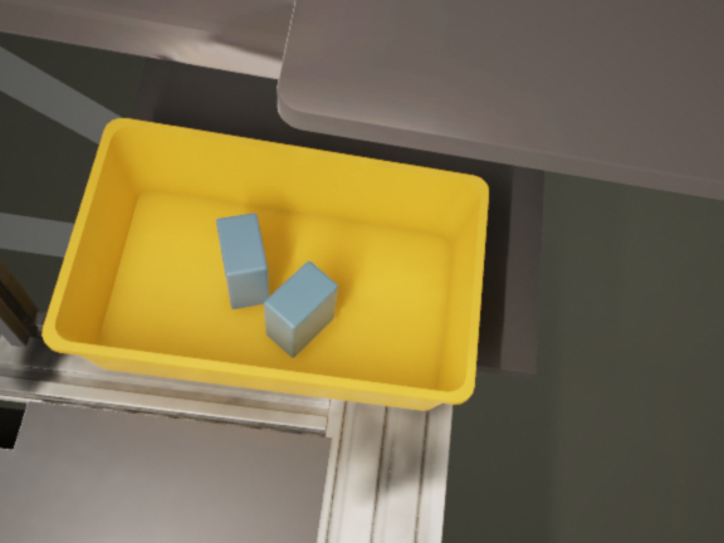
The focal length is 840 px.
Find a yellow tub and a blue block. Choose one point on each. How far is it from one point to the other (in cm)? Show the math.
Yellow tub: at (383, 240), depth ~ 65.7 cm
Blue block: at (236, 231), depth ~ 56.9 cm
Gap across the image ~ 9.3 cm
Depth gap = 65.7 - 56.9 = 8.8 cm
Distance = sqrt(gap across the image**2 + depth gap**2) = sqrt(9.3**2 + 8.8**2) = 12.8 cm
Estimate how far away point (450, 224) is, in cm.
65.3
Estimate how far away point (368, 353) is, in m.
0.618
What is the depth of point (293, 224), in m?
0.650
